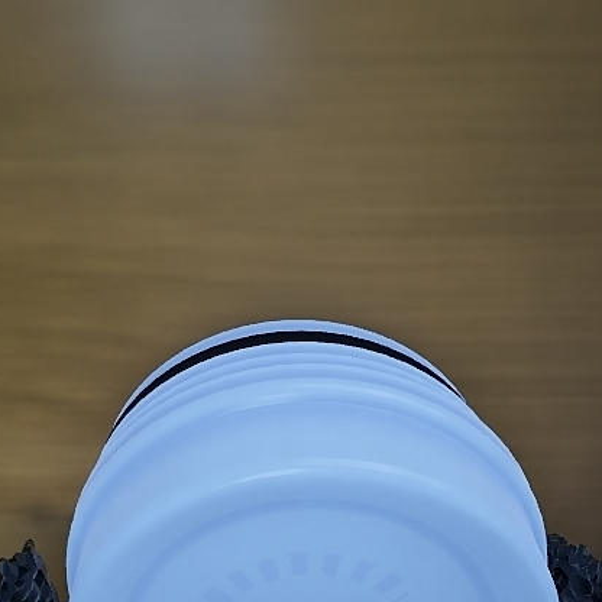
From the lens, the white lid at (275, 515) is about 59 mm away.
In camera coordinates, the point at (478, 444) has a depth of 68 mm.
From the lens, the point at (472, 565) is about 63 mm away.
